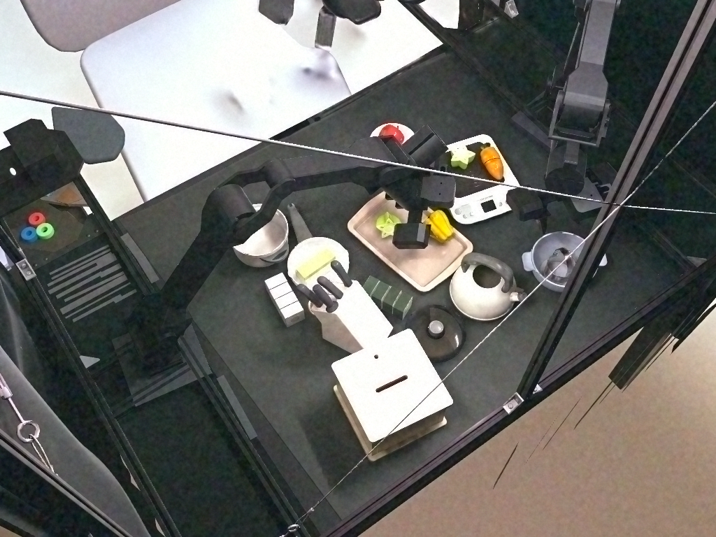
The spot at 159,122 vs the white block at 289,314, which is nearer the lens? the spot at 159,122
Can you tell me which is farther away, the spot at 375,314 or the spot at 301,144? the spot at 301,144
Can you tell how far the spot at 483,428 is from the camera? 1.33 m
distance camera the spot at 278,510 1.26 m
